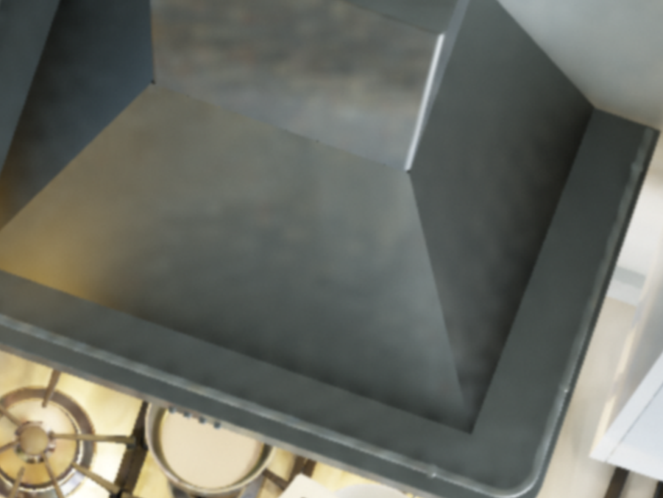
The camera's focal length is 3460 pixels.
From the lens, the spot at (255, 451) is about 4.55 m away.
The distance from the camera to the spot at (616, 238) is 3.82 m.
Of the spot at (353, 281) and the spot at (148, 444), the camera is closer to the spot at (353, 281).
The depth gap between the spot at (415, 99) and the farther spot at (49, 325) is 0.54 m.
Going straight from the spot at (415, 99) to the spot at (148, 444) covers 1.28 m.
